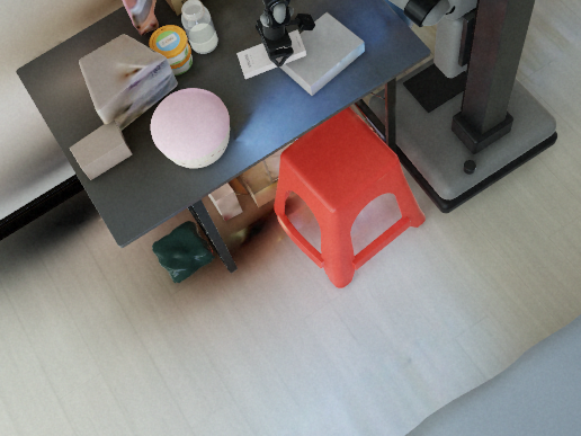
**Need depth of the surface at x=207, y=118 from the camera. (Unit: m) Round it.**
2.0m

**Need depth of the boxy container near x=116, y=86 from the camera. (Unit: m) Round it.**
2.1m

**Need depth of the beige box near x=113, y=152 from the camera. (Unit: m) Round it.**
2.1m

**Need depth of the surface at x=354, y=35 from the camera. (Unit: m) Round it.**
2.1m

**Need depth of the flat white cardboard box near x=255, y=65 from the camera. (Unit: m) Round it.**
2.1m

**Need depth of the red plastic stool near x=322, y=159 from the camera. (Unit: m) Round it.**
2.3m

